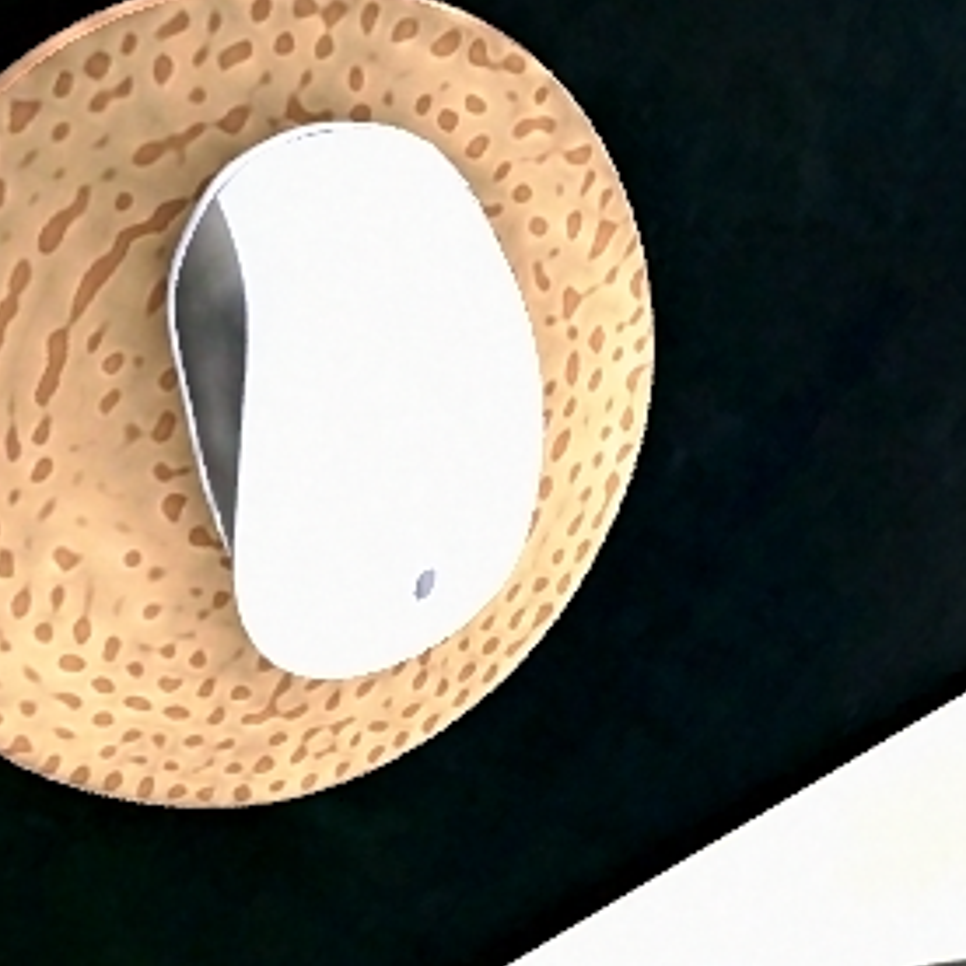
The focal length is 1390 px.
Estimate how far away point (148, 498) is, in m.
0.241
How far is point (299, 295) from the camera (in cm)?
21.3
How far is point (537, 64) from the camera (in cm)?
25.1
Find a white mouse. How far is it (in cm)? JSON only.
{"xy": [330, 439], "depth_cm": 21.6}
